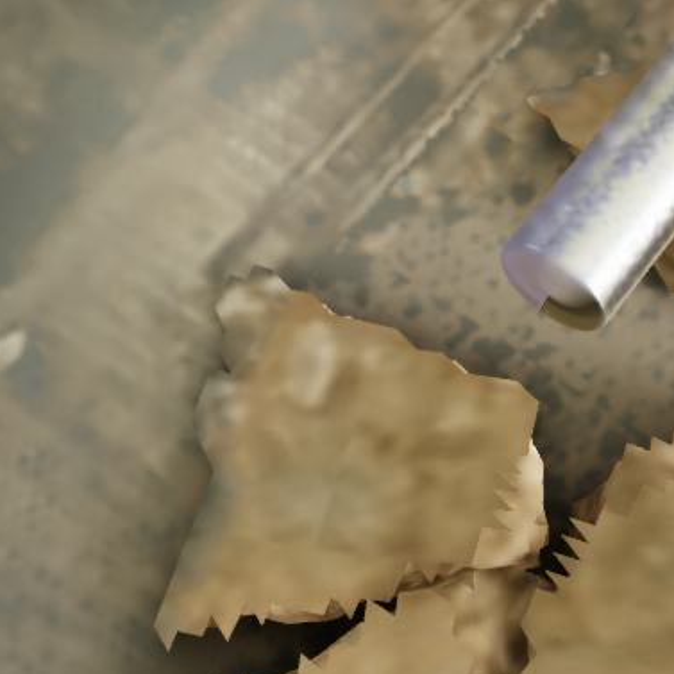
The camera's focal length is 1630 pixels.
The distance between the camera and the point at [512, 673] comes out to 293 mm.
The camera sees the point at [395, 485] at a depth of 311 mm.
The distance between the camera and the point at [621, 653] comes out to 283 mm.
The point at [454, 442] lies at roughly 309 mm from the camera.
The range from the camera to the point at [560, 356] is 340 mm.
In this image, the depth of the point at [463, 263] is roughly 345 mm.
